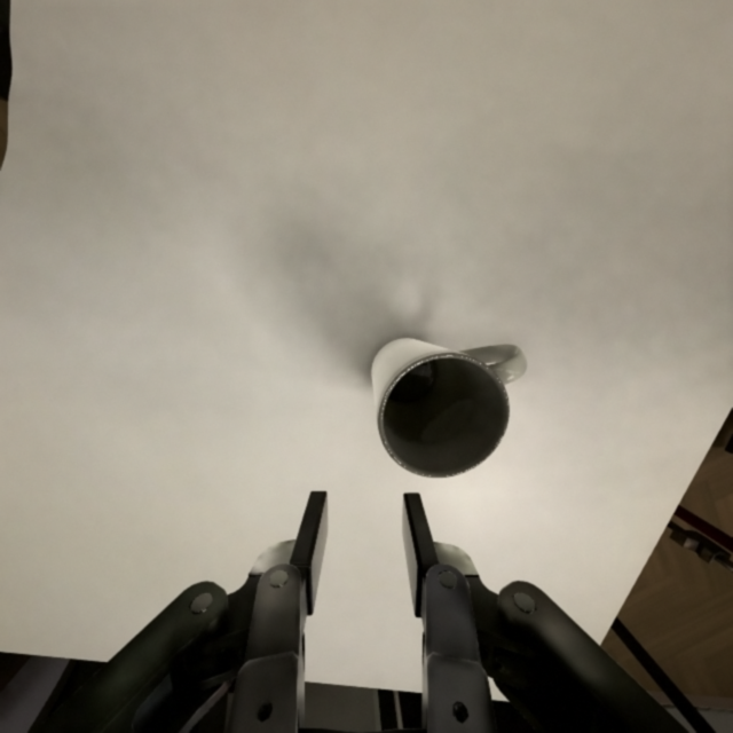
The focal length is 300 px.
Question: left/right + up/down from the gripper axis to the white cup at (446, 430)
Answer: 65 millimetres to the right, 14 millimetres down

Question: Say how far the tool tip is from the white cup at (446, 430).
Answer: Approx. 128 millimetres

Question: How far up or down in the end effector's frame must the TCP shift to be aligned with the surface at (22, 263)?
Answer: 120 millimetres up

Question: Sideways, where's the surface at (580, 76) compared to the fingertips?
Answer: 191 millimetres to the right

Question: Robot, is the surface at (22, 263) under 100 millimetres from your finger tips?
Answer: No

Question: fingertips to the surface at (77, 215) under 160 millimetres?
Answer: No

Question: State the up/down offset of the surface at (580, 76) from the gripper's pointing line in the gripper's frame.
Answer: 283 millimetres up

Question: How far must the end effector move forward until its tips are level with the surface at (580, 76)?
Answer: Approx. 202 millimetres

